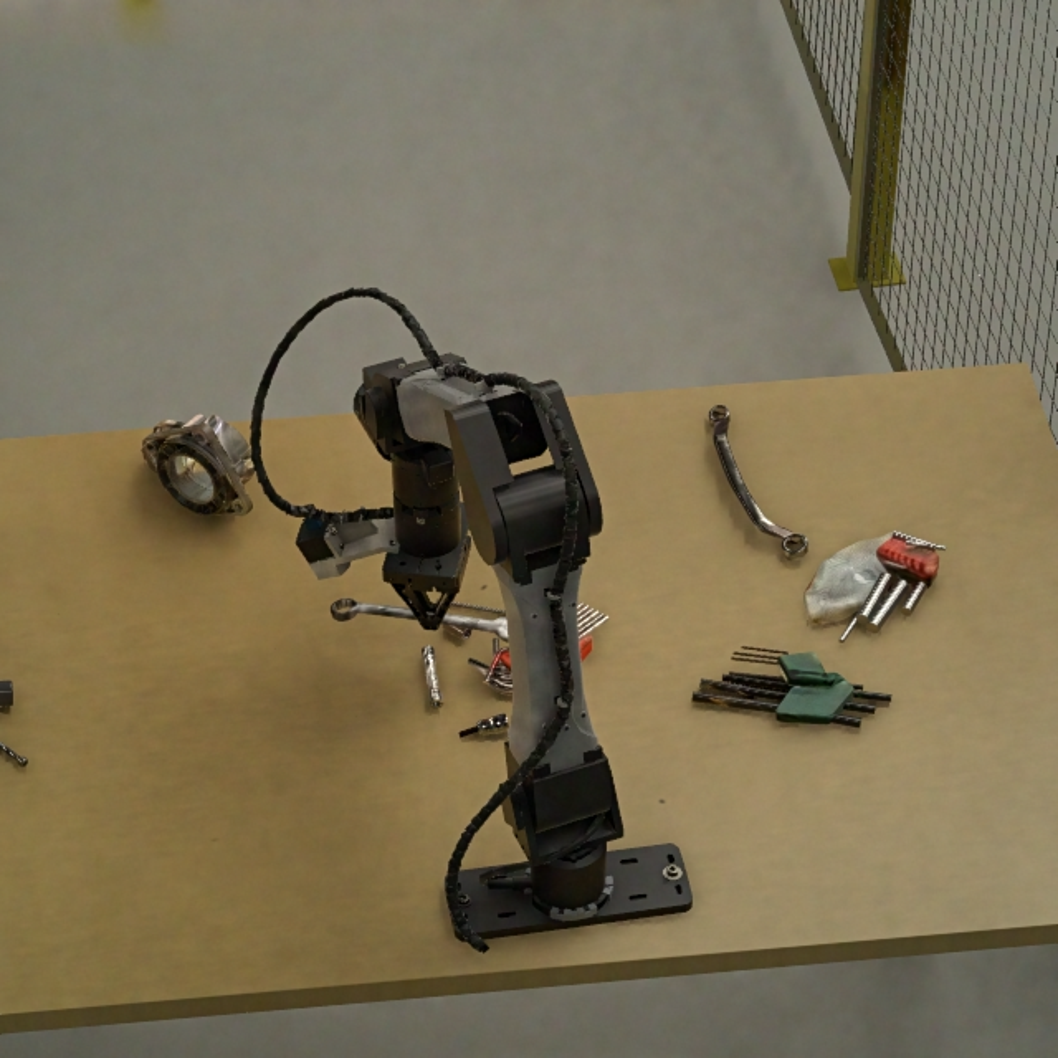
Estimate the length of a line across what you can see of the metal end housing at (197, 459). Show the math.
True span ≈ 9.1 cm
Edge pixels: (197, 415), (197, 514)
Apparent span = 514 - 415 = 99 px
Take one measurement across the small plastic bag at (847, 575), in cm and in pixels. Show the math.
True span ≈ 5.3 cm
Edge pixels: (823, 561), (871, 589)
Apparent span = sqrt((871 - 823)^2 + (589 - 561)^2) = 56 px
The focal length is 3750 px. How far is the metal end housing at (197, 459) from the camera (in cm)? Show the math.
Depth = focal length * true span / apparent span = 3750 * 9.1 / 99 = 344.7 cm
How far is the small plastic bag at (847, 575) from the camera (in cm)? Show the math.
Depth = focal length * true span / apparent span = 3750 * 5.3 / 56 = 354.9 cm
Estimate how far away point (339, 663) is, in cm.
331.5
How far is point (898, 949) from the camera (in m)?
3.091
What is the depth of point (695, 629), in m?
3.345
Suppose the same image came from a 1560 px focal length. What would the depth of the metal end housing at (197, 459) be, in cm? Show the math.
Depth = focal length * true span / apparent span = 1560 * 9.1 / 99 = 143.4 cm
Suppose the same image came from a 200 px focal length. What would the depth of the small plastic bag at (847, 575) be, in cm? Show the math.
Depth = focal length * true span / apparent span = 200 * 5.3 / 56 = 18.9 cm
